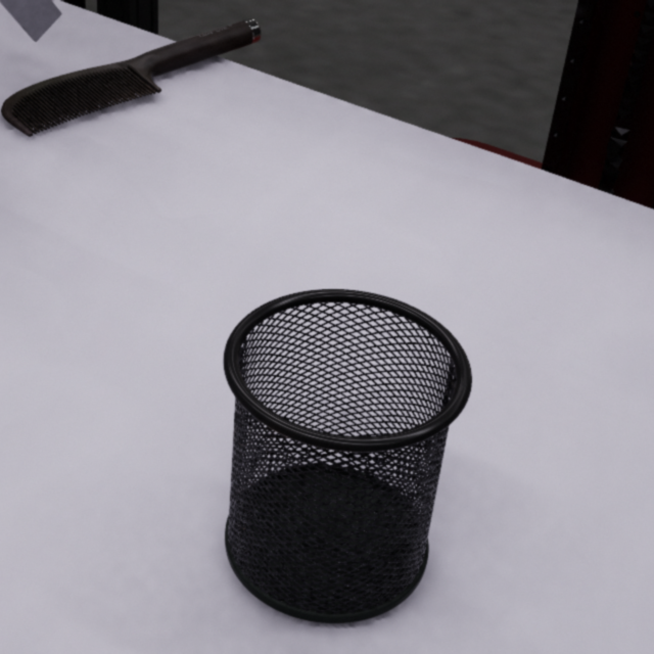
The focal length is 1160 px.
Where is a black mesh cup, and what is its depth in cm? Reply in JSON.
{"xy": [338, 519], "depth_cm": 41.5}
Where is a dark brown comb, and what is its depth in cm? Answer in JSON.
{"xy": [122, 78], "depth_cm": 80.7}
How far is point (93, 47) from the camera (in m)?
0.864
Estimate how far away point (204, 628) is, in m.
0.446
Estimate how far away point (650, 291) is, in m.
0.645
